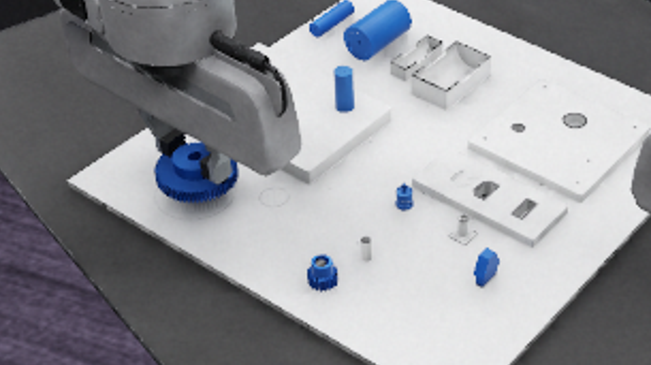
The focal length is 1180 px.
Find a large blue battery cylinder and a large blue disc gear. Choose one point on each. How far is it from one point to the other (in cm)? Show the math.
Large blue battery cylinder: at (374, 26), depth ~ 104.3 cm
Large blue disc gear: at (193, 184), depth ~ 89.3 cm
Difference across the image ~ 19.4 cm
Depth difference = 104.3 - 89.3 = 15.0 cm
Distance = sqrt(difference across the image**2 + depth difference**2) = sqrt(19.4**2 + 15.0**2) = 24.5 cm
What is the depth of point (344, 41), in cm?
105.6
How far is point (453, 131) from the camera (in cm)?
99.3
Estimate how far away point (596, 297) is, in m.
0.873
